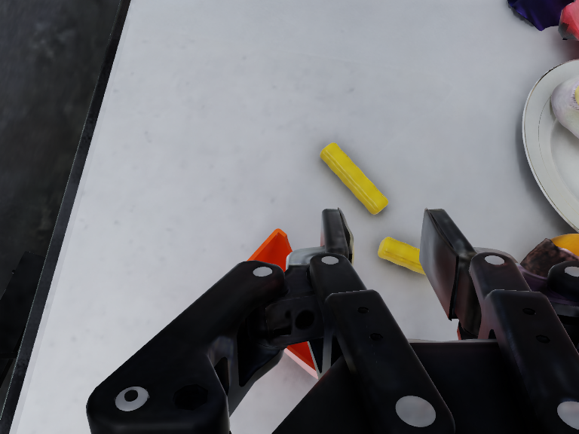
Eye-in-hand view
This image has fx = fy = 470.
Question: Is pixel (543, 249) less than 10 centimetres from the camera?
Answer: no

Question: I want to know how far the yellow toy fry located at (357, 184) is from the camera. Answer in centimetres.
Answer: 29.4 centimetres

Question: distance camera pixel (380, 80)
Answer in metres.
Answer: 0.335 metres

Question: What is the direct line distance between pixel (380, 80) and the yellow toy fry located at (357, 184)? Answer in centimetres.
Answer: 8.9 centimetres

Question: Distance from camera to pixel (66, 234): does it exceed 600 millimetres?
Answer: no

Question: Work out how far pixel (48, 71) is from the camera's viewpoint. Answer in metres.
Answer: 1.233 metres

